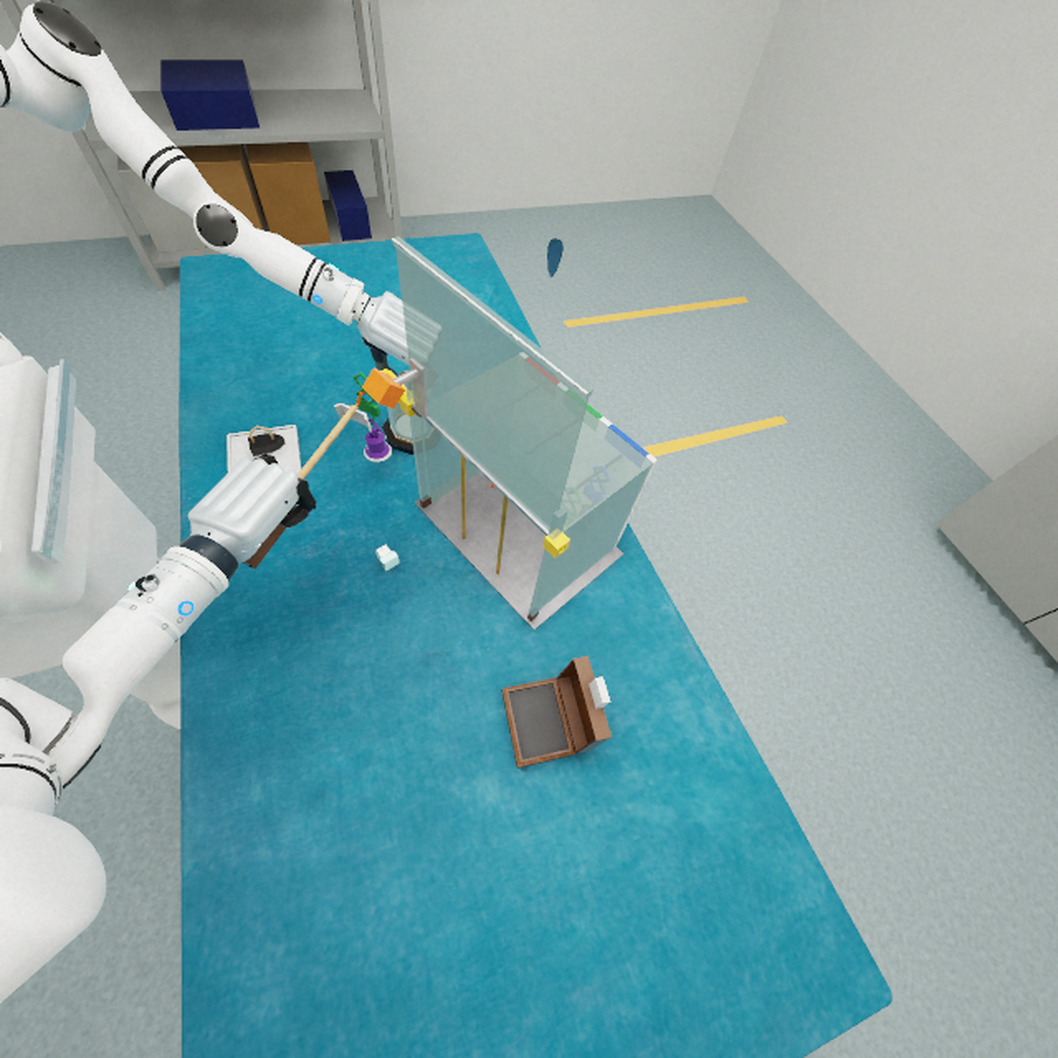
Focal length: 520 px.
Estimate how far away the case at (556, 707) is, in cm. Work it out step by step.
Actual span: about 9.7 cm
Edge pixels: (549, 679), (568, 755)
Apparent span = sqrt((568 - 549)^2 + (755 - 679)^2) = 78 px
Depth = focal length * actual span / apparent span = 520 * 9.7 / 78 = 64.7 cm
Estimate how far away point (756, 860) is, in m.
0.63
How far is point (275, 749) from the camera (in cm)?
64.1
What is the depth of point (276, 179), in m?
2.02
